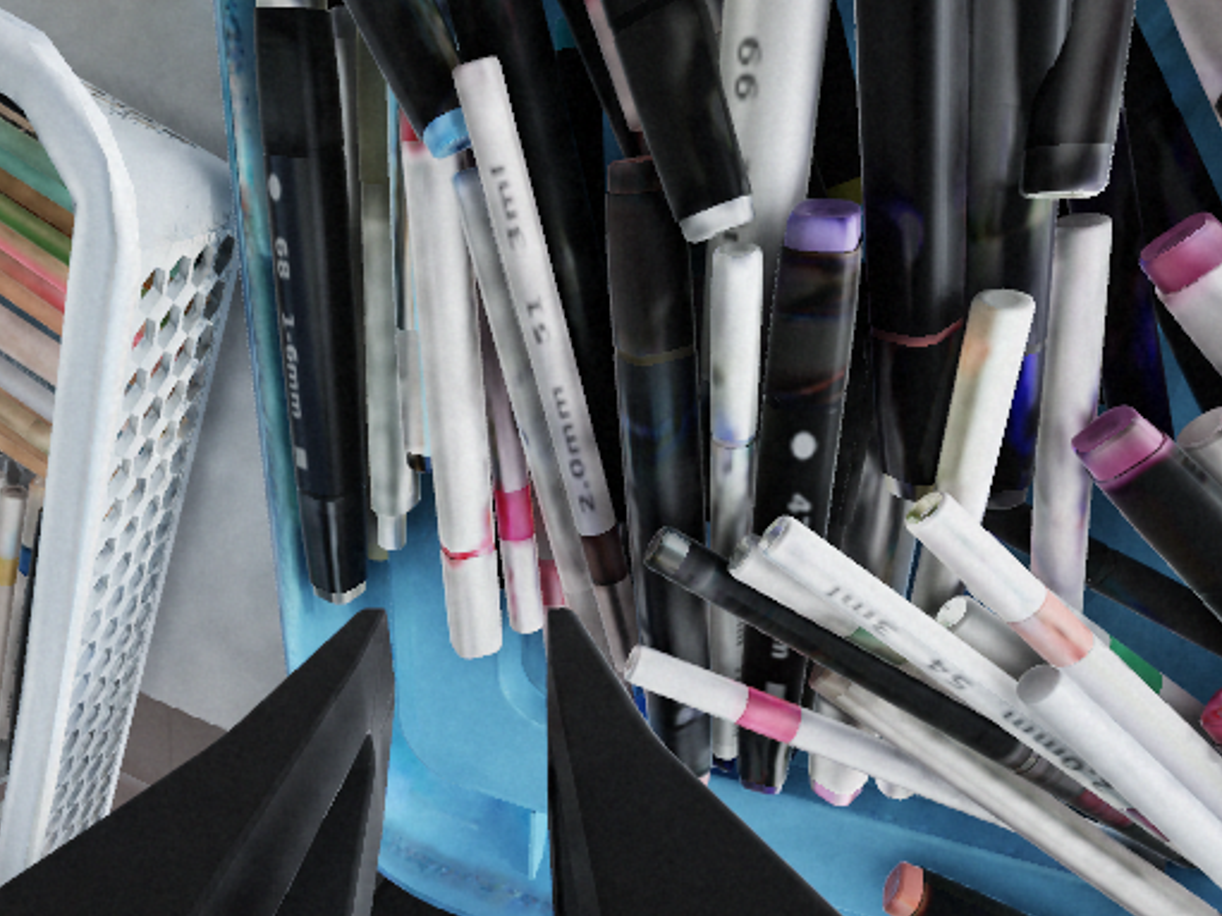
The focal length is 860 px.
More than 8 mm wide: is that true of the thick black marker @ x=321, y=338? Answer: yes
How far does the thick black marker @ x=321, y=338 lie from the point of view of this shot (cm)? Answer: About 21.1 cm from the camera.
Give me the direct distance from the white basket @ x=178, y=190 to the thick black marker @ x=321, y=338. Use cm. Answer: Best guess: 4.5 cm.
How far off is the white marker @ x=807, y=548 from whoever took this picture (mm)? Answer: 158 mm, roughly.
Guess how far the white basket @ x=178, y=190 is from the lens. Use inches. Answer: 7.8 in or so.
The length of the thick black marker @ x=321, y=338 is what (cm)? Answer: Looks like 12.0 cm.
